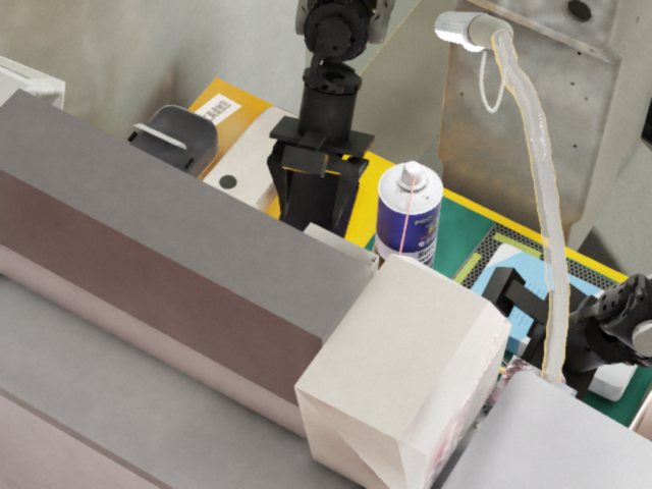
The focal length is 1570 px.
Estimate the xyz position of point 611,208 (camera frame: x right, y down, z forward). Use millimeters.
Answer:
(385, -49, 2121)

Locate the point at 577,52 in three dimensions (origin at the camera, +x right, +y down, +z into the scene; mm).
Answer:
(248, -190, 1554)

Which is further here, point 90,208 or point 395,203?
point 395,203

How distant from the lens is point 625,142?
1771 millimetres

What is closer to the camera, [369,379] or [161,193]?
[369,379]

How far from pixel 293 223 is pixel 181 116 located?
17.8cm

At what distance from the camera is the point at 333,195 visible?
178.0 cm

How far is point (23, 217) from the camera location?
119.4 cm

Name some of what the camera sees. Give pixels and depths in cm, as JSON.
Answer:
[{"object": "long boxy machine", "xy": [329, 360], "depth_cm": 107.5}]

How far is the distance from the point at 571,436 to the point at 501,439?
50 millimetres

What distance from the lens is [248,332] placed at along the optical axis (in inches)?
44.57

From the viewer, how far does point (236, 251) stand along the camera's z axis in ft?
3.68

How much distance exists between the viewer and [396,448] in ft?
3.47

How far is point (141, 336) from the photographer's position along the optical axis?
4.073 ft

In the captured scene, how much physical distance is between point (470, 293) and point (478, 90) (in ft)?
1.98

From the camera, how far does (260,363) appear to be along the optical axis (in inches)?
45.53

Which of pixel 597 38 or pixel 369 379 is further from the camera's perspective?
pixel 597 38

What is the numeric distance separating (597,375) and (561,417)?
0.49m
